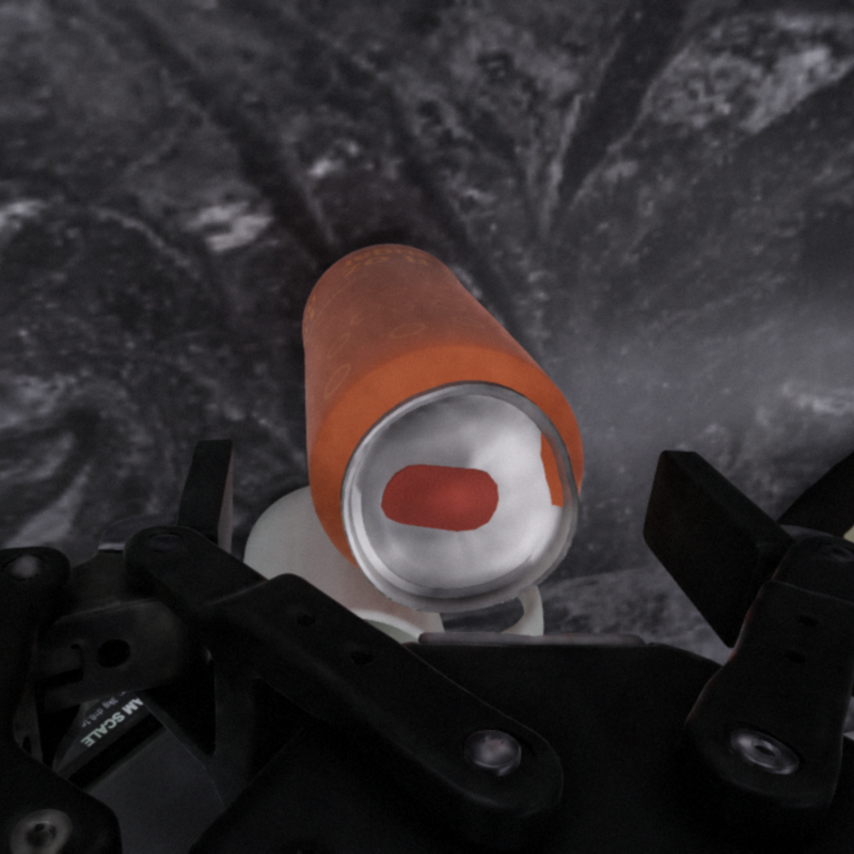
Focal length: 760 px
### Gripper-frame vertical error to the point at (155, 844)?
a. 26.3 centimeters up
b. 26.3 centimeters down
b

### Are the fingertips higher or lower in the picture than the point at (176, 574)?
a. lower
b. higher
b

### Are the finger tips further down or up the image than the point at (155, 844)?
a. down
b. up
b

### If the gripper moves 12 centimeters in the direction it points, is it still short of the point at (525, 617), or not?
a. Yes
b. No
b

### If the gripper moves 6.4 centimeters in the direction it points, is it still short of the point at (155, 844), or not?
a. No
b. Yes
b

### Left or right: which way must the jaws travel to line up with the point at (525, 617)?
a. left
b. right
b

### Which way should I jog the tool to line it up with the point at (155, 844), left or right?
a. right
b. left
b

